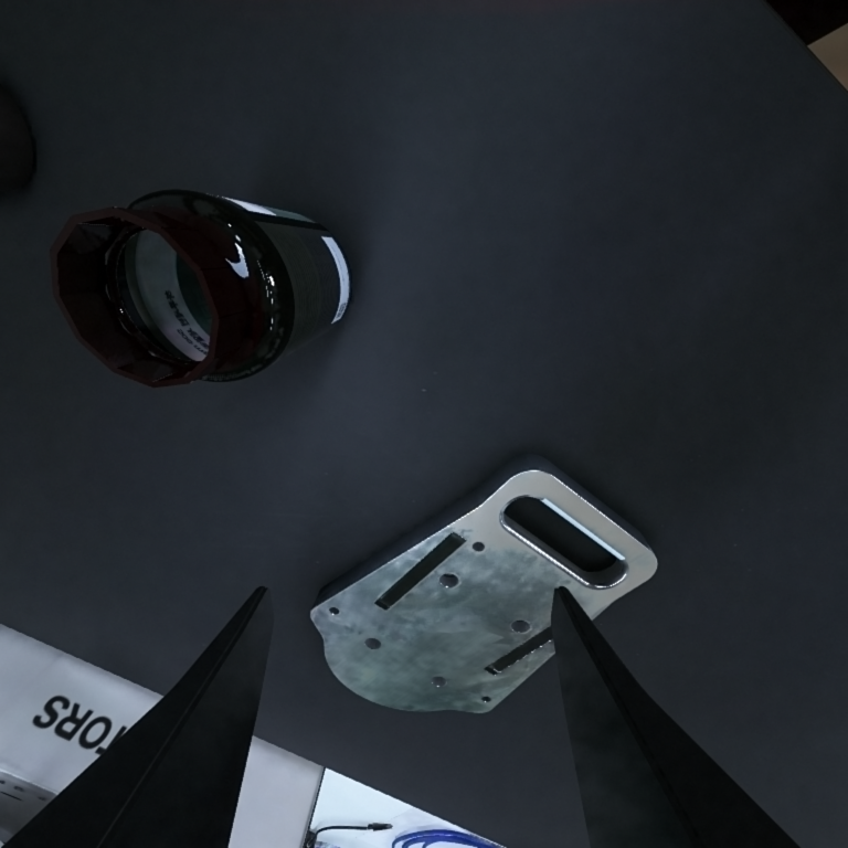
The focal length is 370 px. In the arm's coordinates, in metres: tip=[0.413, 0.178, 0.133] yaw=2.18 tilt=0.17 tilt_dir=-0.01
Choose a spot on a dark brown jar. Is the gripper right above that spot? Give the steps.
Dark brown jar: pixel (228, 286)
Going straight down, the gripper lands at: (441, 401)
Offset right in the picture ~ -0.059 m
Offset up in the picture ~ 0.075 m
Picture right, in the arm's axes = (cos(yaw), sin(yaw)) = (cos(2.18), sin(2.18)) = (-0.572, 0.820)
Picture up, in the arm's axes = (-sin(yaw), cos(yaw)) = (-0.820, -0.572)
Move = offset right * picture right + offset up * picture up = -0.059 * (-0.572, 0.820) + 0.075 * (-0.820, -0.572) = (-0.028, -0.091) m
New position = tip + move = (0.413, 0.178) + (-0.028, -0.091) = (0.385, 0.087) m
Distance to move = sqrt((-0.028)**2 + (-0.091)**2) = 0.095 m
Lined up (within 0.02 m)? 0.095 >= 0.02, so no
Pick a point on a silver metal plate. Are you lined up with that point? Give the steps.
Silver metal plate: pixel (415, 653)
Going straight down, the gripper lands at: (441, 401)
Offset right in the picture ~ -0.016 m
Offset up in the picture ~ -0.218 m
Picture right, in the arm's axes = (cos(yaw), sin(yaw)) = (cos(2.18), sin(2.18)) = (-0.572, 0.820)
Picture up, in the arm's axes = (-sin(yaw), cos(yaw)) = (-0.820, -0.572)
Move = offset right * picture right + offset up * picture up = -0.016 * (-0.572, 0.820) + (-0.218) * (-0.820, -0.572) = (0.188, 0.112) m
New position = tip + move = (0.413, 0.178) + (0.188, 0.112) = (0.601, 0.290) m
Distance to move = sqrt(0.188**2 + 0.112**2) = 0.219 m
Lined up (within 0.02 m)? 0.219 >= 0.02, so no
